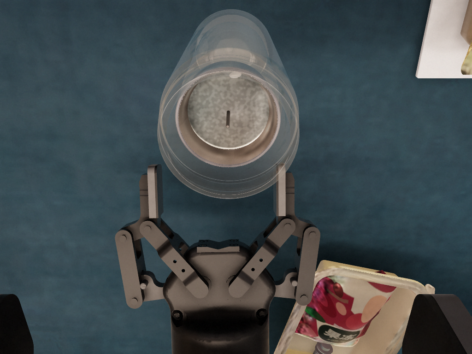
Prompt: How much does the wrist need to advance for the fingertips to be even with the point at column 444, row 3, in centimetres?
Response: 27.1 cm

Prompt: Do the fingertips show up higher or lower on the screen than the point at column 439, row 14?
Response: Lower

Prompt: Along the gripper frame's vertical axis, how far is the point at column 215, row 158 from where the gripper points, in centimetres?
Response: Down by 1.9 cm

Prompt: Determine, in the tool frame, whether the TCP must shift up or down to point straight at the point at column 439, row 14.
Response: Up

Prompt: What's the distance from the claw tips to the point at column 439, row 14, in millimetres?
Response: 319 mm

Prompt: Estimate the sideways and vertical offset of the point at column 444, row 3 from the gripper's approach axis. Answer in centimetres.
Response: Right by 16.5 cm and up by 4.1 cm

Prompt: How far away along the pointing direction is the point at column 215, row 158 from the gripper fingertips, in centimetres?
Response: 11.9 cm

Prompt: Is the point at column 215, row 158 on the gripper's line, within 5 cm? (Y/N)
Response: Y

